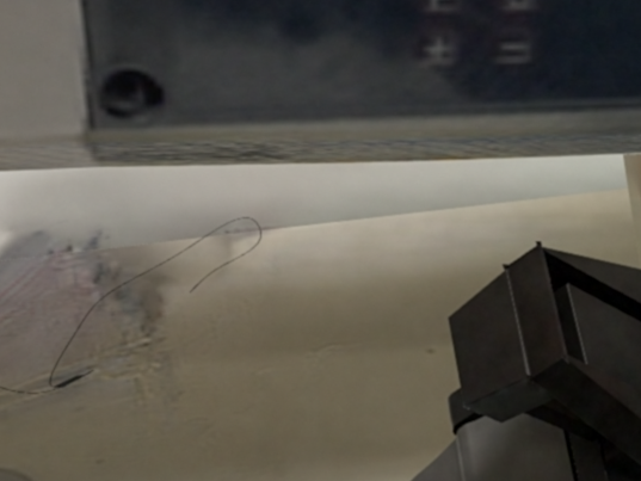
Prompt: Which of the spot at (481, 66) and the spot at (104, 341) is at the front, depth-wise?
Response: the spot at (481, 66)

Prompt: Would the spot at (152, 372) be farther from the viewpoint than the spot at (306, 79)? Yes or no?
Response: yes

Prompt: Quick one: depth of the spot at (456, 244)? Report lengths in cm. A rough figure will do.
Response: approximately 50 centimeters

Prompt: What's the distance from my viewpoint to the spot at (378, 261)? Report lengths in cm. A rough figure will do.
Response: approximately 49 centimeters

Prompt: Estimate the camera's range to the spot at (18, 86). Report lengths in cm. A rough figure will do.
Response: approximately 30 centimeters

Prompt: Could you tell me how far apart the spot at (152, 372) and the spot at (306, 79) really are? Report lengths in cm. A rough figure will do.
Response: approximately 17 centimeters

